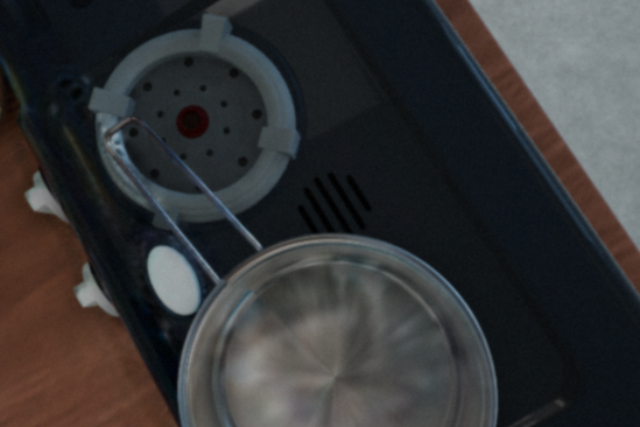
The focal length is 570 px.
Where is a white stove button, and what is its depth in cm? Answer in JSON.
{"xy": [166, 277], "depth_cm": 22.2}
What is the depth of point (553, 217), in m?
0.205
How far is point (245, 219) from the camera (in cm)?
22.3
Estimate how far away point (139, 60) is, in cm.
22.7
